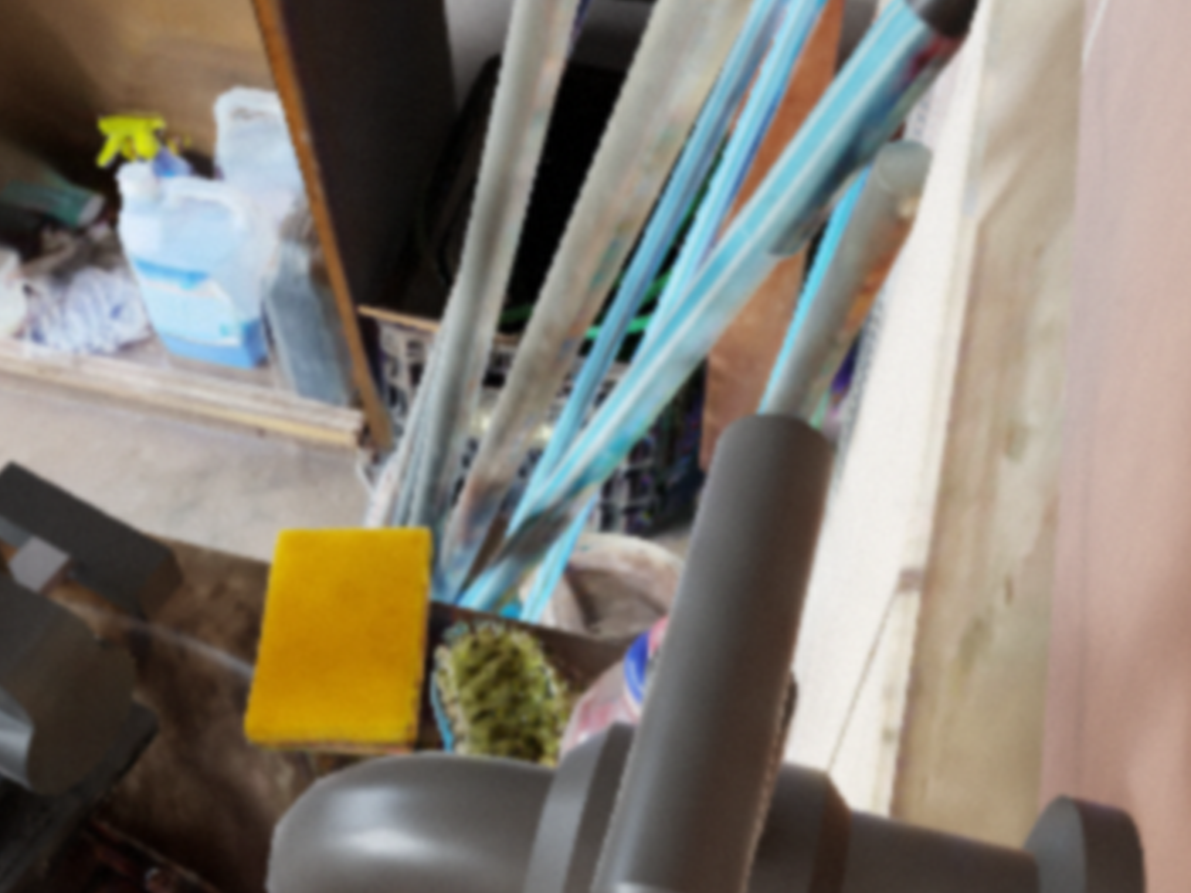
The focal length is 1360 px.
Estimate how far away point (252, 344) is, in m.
1.806
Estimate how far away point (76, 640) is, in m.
0.453
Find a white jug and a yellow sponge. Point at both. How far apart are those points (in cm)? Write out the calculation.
White jug: pixel (184, 219), depth ≈ 171.9 cm
Yellow sponge: pixel (347, 633), depth ≈ 60.7 cm
Offset in the image plane ≈ 60.2 cm
Depth offset = 171.9 − 60.7 = 111.2 cm
Straight-line distance = √(offset in the image plane² + depth offset²) = √(60.2² + 111.2²) = 126.4 cm
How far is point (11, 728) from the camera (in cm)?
45.2
